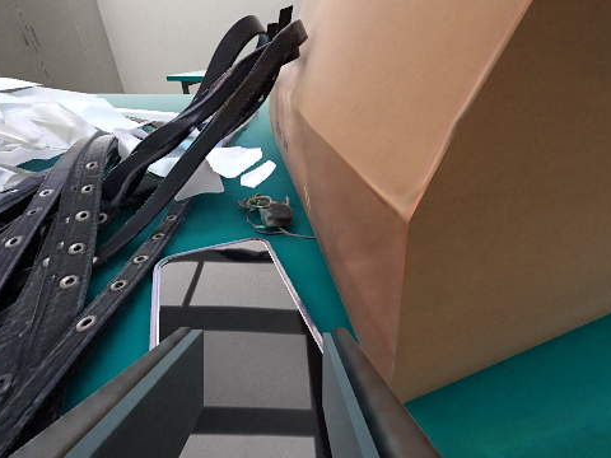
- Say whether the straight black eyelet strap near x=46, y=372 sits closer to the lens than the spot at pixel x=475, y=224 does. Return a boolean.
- false
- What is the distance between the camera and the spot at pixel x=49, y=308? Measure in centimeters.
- 13.6 centimeters
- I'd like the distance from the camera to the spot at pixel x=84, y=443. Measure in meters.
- 0.031 meters
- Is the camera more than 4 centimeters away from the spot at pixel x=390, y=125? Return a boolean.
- true
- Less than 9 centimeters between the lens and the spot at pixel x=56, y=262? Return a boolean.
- false
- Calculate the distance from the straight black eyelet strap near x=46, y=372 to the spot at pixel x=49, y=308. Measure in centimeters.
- 4.6 centimeters
